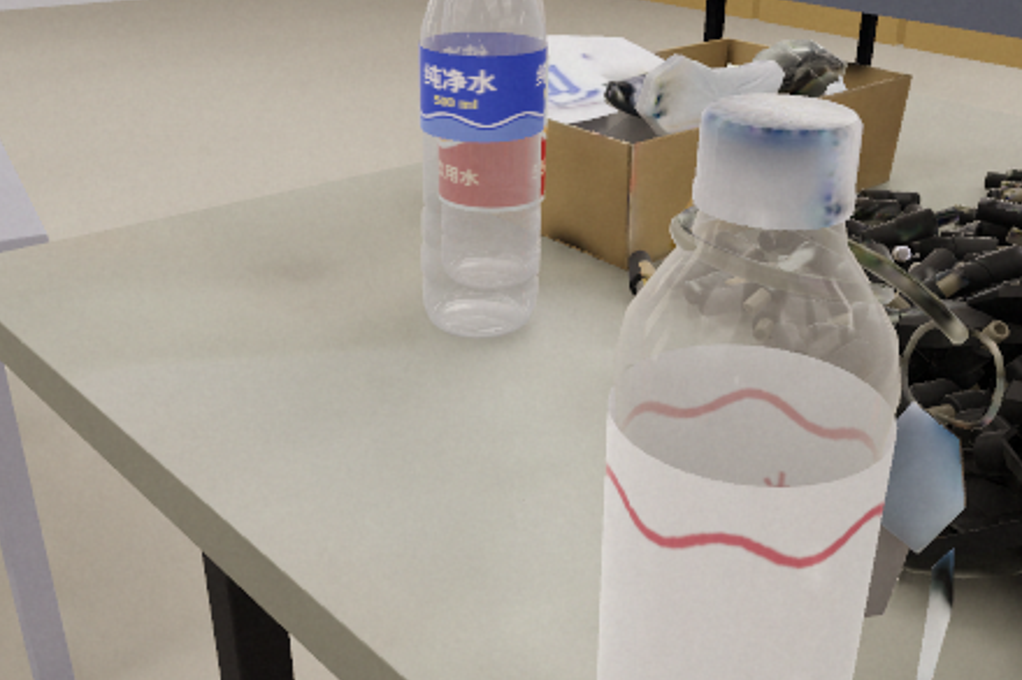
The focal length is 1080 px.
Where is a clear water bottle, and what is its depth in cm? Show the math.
Position in the image: (463, 219)
Edges: (422, 145), (541, 145)
Apparent span = 541 − 422 = 119 px
Physical span ≈ 6.2 cm
Depth = focal length × physical span / apparent span = 1080 × 6.2 / 119 = 56.3 cm
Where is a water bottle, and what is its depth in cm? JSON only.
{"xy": [793, 356], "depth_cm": 20.8}
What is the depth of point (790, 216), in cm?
20.5
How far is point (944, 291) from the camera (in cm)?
53.6
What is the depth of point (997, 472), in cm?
43.8
